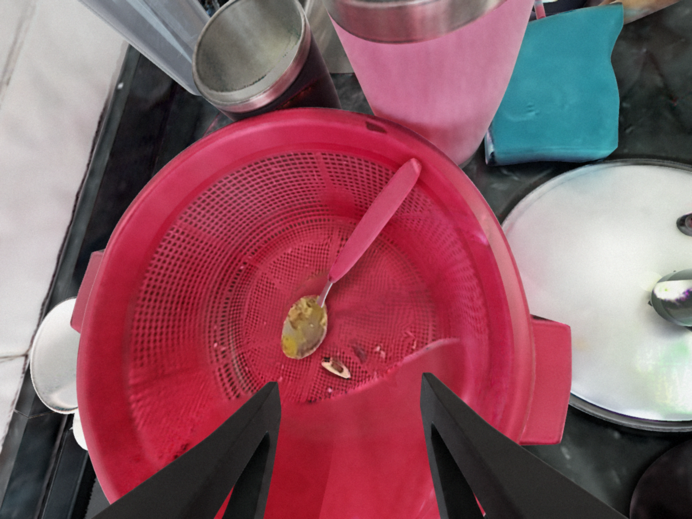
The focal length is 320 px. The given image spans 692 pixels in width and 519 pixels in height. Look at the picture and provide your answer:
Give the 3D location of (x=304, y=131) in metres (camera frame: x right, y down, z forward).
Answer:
(-0.026, -0.080, 0.199)

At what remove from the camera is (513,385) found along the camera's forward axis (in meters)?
0.133

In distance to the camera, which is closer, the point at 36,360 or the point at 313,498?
the point at 313,498

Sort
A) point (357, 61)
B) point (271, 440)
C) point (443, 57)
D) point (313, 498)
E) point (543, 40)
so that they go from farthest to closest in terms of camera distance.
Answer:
point (543, 40), point (313, 498), point (357, 61), point (443, 57), point (271, 440)

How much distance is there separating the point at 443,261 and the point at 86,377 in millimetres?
236

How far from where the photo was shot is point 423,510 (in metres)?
0.154

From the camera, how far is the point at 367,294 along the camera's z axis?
0.837 feet

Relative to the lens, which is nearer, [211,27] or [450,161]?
[450,161]

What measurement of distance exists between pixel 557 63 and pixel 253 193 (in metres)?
0.243

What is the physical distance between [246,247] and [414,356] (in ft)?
0.554

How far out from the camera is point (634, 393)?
0.186 metres

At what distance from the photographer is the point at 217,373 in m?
0.267

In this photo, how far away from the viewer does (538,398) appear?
0.133m

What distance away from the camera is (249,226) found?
0.901 ft

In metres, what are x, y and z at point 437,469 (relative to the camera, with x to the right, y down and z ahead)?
(0.025, 0.057, 0.086)

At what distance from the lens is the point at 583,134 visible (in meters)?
0.214

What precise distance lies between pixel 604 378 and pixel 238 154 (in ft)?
0.893
